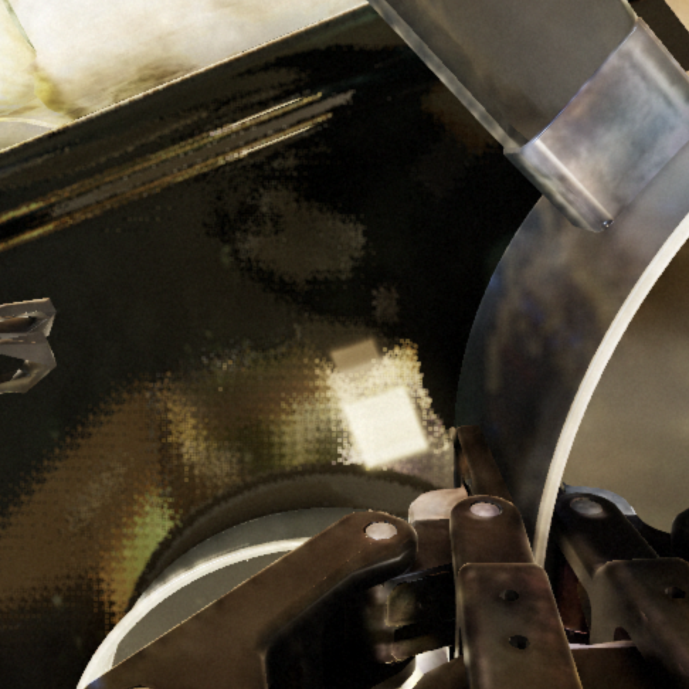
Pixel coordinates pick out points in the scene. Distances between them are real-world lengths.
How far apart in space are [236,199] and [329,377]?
0.07 meters

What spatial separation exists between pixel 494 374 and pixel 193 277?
0.15m

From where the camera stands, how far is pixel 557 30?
118 mm

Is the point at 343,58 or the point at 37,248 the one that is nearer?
the point at 343,58

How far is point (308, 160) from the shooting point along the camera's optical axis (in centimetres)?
26.5

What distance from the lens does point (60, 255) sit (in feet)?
0.90

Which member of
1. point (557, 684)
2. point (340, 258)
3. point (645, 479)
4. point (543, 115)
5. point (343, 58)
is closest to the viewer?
point (557, 684)

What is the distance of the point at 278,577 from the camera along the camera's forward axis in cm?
10.7

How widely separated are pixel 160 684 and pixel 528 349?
0.291ft

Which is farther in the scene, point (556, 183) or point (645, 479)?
point (645, 479)

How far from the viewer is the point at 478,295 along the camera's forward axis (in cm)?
27.4

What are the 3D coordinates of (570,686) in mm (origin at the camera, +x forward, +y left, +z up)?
(79, -24, -37)

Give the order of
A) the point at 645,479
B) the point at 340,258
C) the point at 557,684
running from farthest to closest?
1. the point at 340,258
2. the point at 645,479
3. the point at 557,684

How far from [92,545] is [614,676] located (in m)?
0.25

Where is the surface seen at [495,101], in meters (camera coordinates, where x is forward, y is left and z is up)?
(0.122, -0.024, 0.039)

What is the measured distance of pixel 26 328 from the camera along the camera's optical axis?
110 mm

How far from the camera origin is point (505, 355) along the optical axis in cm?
15.5

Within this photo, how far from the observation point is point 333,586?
0.348ft

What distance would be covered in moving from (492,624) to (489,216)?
19.8 cm

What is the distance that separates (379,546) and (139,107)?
194 millimetres

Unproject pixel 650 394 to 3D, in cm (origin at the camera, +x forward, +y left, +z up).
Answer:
(20.8, -8.5, -1.4)

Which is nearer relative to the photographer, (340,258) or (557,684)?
(557,684)

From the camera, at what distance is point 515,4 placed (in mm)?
115
